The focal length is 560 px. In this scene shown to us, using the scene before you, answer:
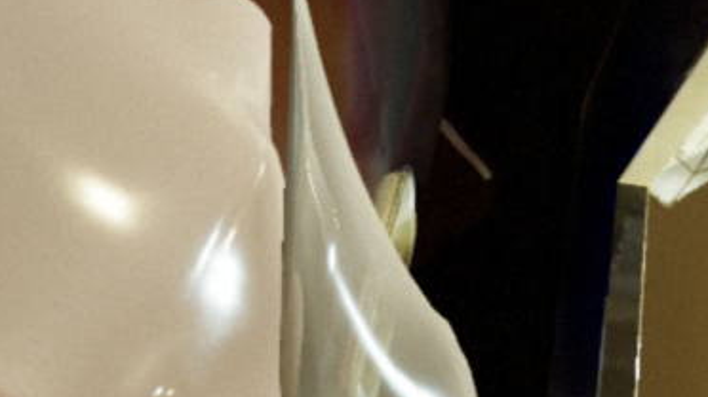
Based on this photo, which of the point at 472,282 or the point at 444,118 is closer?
the point at 472,282

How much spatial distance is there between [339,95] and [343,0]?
0.051 m

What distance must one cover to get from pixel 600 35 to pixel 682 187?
0.237 m

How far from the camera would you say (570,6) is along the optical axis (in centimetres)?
68.9

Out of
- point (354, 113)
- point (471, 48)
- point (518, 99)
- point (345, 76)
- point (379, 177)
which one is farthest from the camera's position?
point (518, 99)

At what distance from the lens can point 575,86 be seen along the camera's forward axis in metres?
0.824

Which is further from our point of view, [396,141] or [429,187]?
[429,187]

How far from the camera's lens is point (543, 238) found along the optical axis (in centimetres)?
77.3

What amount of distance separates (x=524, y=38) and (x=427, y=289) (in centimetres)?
37.1

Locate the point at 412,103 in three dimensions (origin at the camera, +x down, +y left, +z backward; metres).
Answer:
(-0.097, -0.060, -0.569)

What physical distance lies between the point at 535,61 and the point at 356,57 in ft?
1.766

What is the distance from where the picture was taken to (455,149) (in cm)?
85.4

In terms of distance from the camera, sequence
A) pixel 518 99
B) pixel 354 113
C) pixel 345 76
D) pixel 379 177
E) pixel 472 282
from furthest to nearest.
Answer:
pixel 518 99
pixel 472 282
pixel 379 177
pixel 354 113
pixel 345 76

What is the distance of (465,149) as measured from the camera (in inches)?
33.53

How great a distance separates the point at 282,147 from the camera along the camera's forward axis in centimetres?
25.0

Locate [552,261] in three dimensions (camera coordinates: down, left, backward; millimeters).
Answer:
(87, -276, -757)

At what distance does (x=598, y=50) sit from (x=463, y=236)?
313mm

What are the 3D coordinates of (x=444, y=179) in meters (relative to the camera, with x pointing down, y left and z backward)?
(-0.028, -0.137, -0.834)

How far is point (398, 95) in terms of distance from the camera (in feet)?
1.615

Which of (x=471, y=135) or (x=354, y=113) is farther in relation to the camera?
(x=471, y=135)

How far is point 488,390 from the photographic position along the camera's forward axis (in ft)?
2.286

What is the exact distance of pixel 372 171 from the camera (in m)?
0.440

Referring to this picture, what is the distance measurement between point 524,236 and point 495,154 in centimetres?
13.8
